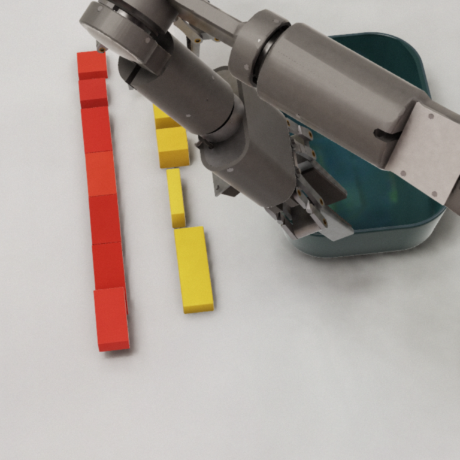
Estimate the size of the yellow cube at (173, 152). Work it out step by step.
True span: about 3.9 cm
Edges: (170, 127), (175, 167)
Span in pixels = sqrt((175 - 170)^2 + (167 - 127)^2) = 40 px
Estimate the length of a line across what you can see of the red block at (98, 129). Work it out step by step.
True span: about 2.8 cm
Edges: (82, 131), (110, 128)
Span in pixels = sqrt((110 - 82)^2 + (131 - 128)^2) = 28 px
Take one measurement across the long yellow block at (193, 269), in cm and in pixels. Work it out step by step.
True span: about 2.8 cm
Edges: (178, 271), (208, 268)
Span in pixels = sqrt((208 - 178)^2 + (271 - 268)^2) = 30 px
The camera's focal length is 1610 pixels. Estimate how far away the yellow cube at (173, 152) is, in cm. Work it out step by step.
Distance from the camera = focal length * true span / span in pixels = 1610 * 3.9 / 40 = 157.0 cm
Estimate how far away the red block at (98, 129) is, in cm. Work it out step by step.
Distance from the camera = focal length * true span / span in pixels = 1610 * 2.8 / 28 = 161.0 cm
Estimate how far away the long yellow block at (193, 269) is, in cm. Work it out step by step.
Distance from the camera = focal length * true span / span in pixels = 1610 * 2.8 / 30 = 150.3 cm
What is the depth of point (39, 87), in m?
1.64
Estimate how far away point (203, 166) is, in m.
1.57
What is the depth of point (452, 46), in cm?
166.2
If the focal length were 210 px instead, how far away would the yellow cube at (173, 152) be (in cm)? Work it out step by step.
Distance from the camera = focal length * true span / span in pixels = 210 * 3.9 / 40 = 20.5 cm
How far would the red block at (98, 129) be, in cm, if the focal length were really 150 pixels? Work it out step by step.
Distance from the camera = focal length * true span / span in pixels = 150 * 2.8 / 28 = 15.0 cm
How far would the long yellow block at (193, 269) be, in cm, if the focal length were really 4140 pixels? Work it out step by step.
Distance from the camera = focal length * true span / span in pixels = 4140 * 2.8 / 30 = 386.4 cm
